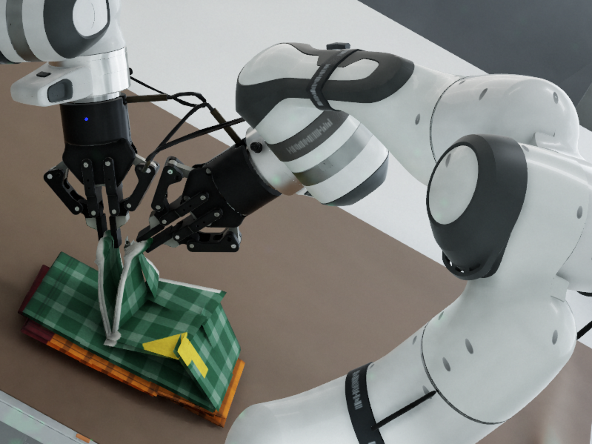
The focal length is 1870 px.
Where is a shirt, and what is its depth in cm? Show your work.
Pixel: (156, 321)
Opposite edges: (54, 261), (239, 354)
Size in pixels = √((239 - 54)² + (354 - 261)²) = 207 px
True size ≈ 24.3 cm
Distance from the camera = focal length · true size / size in pixels = 1870 · 24.3 / 207 = 219.5 cm
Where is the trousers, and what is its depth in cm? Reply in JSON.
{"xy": [47, 334], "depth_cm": 207.7}
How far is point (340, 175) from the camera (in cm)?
190.3
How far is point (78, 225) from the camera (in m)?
2.325
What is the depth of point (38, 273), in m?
2.182
